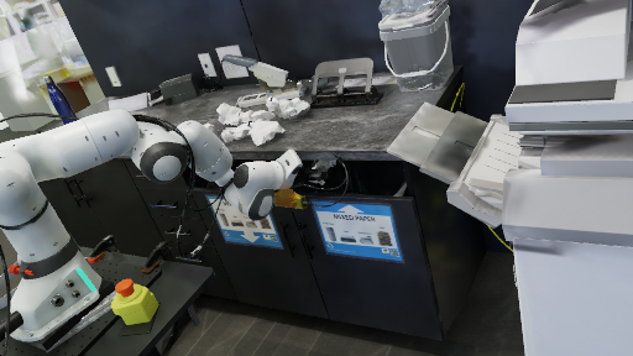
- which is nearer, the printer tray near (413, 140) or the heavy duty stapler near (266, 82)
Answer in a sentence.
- In the depth comparison of the printer tray near (413, 140) and the heavy duty stapler near (266, 82), the closer one is the printer tray.
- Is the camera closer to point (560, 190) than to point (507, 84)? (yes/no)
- yes
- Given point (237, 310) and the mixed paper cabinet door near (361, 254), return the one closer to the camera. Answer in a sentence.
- In the comparison between point (237, 310) and the mixed paper cabinet door near (361, 254), the closer to the camera is the mixed paper cabinet door near (361, 254).
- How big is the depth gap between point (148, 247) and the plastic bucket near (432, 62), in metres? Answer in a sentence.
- Point (148, 247) is farther from the camera than the plastic bucket near (432, 62) by 0.72 m.
